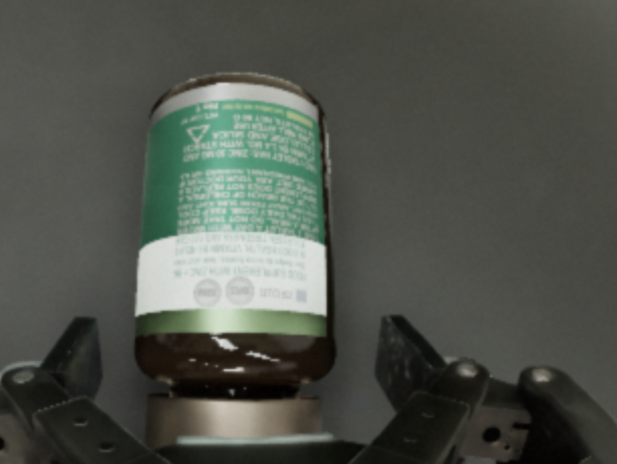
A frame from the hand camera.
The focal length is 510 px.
Operator: For this photo, is the supplement bottle at pixel <226, 136> or the surface at <456, 43> closer to the camera?
1: the supplement bottle at pixel <226, 136>
2: the surface at <456, 43>
Robot: 1
Operator: Depth estimate for the surface at <35, 158>, please.
1: 19.3 centimeters
2: 10.3 centimeters
3: 36.2 centimeters
4: 67.8 centimeters
Robot: 1
Operator: the surface at <492, 11> further from lens than the surface at <53, 440>
1: No
2: Yes
Robot: 2
Operator: Please tell me the depth of the surface at <349, 178> as seen from the camera.
1: 13.1 centimeters
2: 21.7 centimeters
Robot: 2
Operator: How far off is the surface at <341, 39> from whoever took this picture?
1: 7.1 centimeters
2: 23.9 centimeters
3: 13.0 centimeters
4: 43.8 centimeters
Robot: 2
